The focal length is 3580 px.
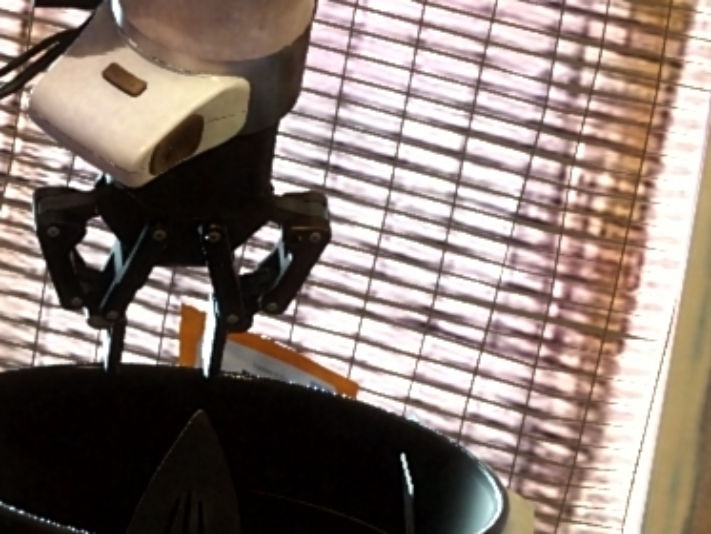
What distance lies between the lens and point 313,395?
1.783 m

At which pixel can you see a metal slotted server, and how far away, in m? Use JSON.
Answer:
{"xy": [185, 464], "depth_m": 1.772}

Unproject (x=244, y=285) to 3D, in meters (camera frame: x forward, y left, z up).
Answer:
(1.689, 0.052, -0.009)

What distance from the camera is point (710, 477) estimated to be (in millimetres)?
2872

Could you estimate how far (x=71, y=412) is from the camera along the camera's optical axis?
1.767 metres

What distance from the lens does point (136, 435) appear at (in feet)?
5.855

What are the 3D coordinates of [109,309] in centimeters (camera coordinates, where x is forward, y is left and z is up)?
(167.2, 11.5, -2.0)

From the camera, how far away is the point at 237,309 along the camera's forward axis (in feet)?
5.515

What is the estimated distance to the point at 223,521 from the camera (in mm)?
1782

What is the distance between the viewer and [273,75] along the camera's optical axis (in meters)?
1.553

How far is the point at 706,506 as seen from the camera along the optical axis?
2.879m
